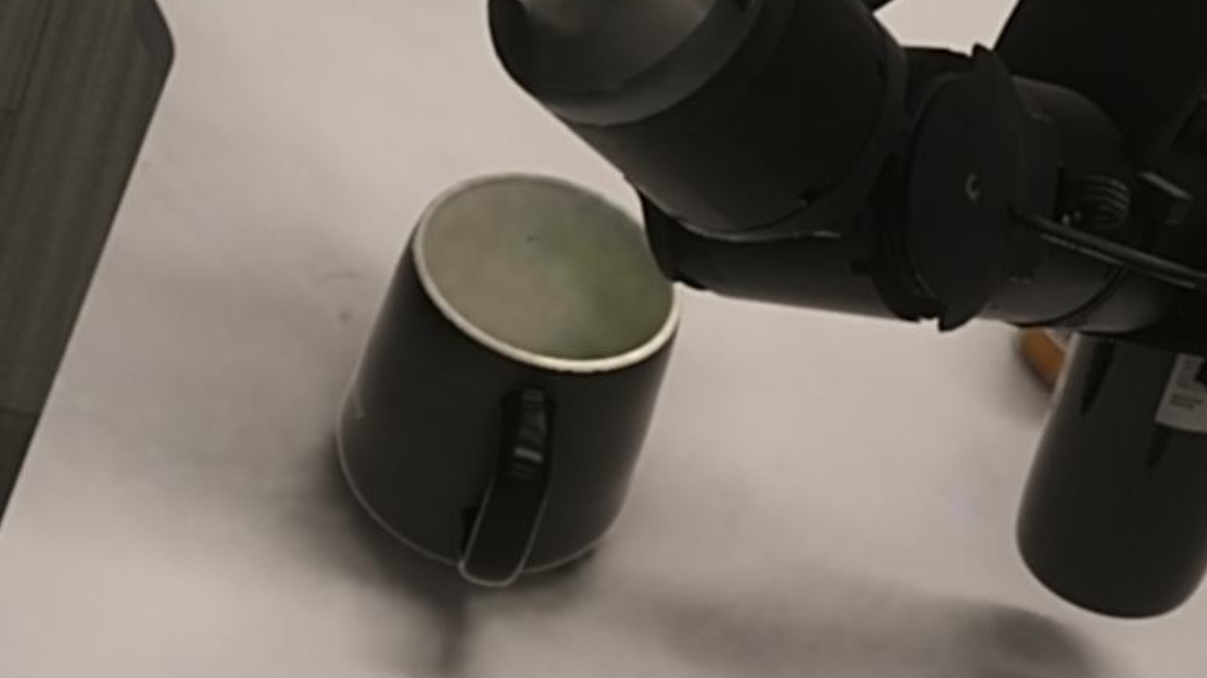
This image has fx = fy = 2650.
teleop here, will the black mug fit between the pads at 61mm open? Reply YES or NO. Answer: NO
